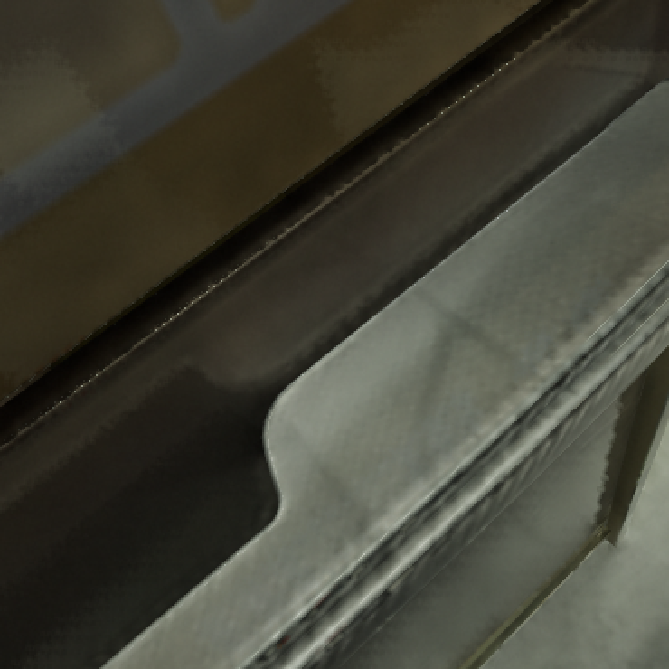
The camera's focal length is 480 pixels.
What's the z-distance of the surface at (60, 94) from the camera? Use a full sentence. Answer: The distance from the camera to the surface at (60, 94) comes out to 4.7 cm.
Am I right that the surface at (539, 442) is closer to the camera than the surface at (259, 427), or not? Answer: yes
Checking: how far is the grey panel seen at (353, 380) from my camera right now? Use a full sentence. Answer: From the lens, the grey panel seen at (353, 380) is about 8.7 cm away.
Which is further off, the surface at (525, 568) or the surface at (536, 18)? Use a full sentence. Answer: For the surface at (525, 568) versus the surface at (536, 18), the deeper object is the surface at (525, 568).
